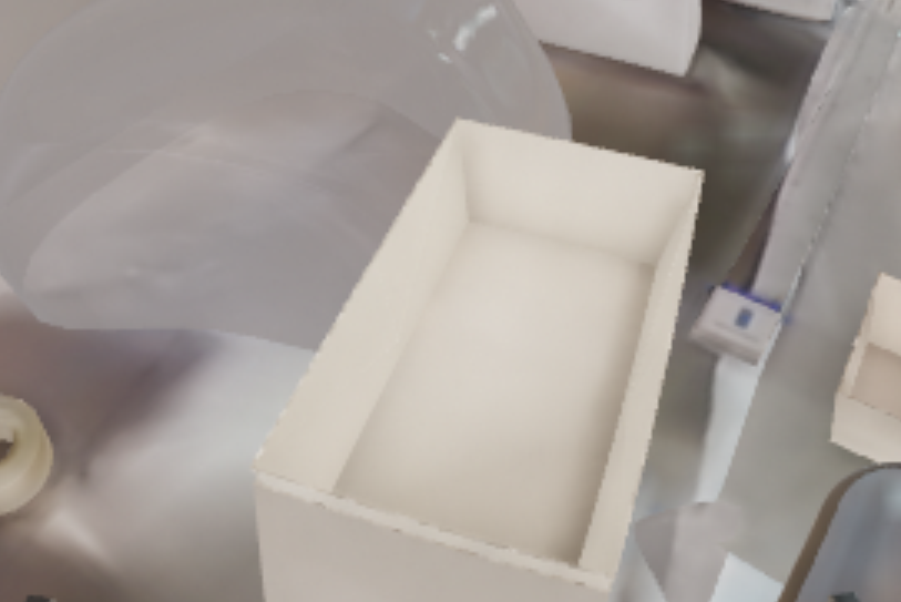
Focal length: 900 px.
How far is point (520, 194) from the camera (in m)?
0.30
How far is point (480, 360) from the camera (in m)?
0.26
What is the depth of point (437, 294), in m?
0.28
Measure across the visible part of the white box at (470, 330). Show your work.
True size ≈ 8.3 cm
Endpoints: (349, 297), (661, 382)
Apparent size = √((661 − 349)² + (382 − 297)²) = 323 px
